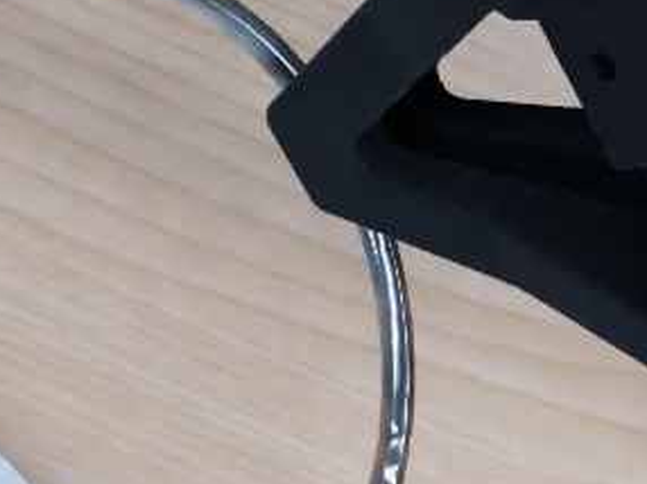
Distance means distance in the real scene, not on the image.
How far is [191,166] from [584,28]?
0.291 metres

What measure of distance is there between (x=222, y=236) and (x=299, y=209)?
1.7 centimetres

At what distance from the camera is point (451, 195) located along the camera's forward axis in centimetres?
26.5

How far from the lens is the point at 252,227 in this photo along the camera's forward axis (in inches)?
18.50

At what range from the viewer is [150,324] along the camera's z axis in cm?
46.2

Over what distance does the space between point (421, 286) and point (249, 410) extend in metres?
0.043

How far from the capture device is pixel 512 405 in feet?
1.571

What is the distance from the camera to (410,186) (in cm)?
26.9

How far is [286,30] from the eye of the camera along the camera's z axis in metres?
0.477

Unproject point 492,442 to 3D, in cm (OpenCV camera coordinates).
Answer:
(3.4, 4.0, 47.7)

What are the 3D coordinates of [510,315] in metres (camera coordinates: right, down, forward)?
(0.038, 0.015, 0.482)

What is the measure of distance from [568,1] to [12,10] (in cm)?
29.4

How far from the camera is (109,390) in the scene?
45.8 cm

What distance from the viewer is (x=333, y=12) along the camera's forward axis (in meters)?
0.481

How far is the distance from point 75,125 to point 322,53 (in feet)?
0.670

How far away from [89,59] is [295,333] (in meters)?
0.067

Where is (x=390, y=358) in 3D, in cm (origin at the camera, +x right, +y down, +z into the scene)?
(0.8, 1.4, 28.8)

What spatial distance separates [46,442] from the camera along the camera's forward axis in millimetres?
453
